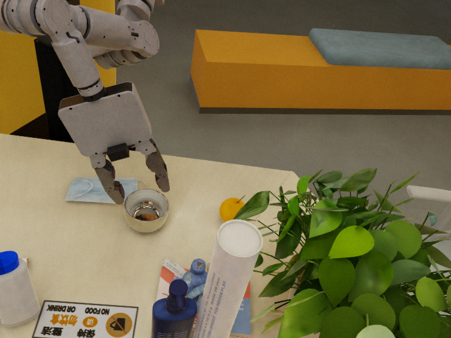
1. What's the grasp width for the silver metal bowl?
108 mm
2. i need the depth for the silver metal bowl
1086 mm
